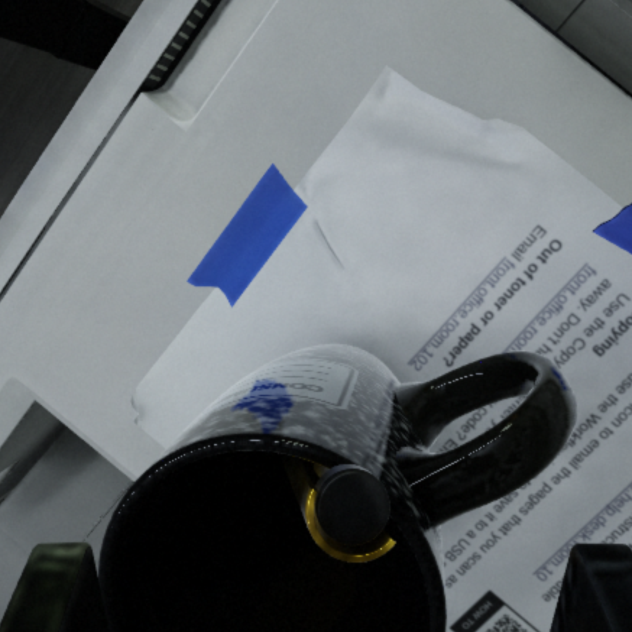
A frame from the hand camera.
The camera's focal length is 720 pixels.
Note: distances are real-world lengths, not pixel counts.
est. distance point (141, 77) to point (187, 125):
3 cm
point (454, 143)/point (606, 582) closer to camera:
point (606, 582)
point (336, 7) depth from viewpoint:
30 cm
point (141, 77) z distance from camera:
32 cm
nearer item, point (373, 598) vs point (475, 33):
point (373, 598)
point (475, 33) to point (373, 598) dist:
22 cm
